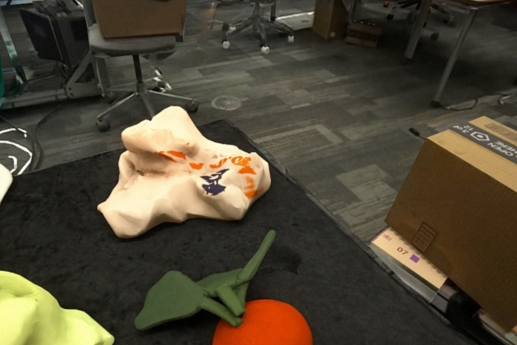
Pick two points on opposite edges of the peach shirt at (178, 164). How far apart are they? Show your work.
Real size: about 14.1 cm
Endpoints: (169, 106), (188, 218)
Size in the image = sqrt((188 - 169)^2 + (218 - 106)^2) = 114 px
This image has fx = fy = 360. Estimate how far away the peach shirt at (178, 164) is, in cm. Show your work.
Distance = focal length * real size / size in the image = 360 * 14.1 / 114 = 44.5 cm
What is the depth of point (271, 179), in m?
0.512
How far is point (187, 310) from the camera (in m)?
0.303
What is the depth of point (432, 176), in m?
0.752
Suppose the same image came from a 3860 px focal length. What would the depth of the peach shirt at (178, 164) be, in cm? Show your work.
Distance = focal length * real size / size in the image = 3860 * 14.1 / 114 = 477.4 cm
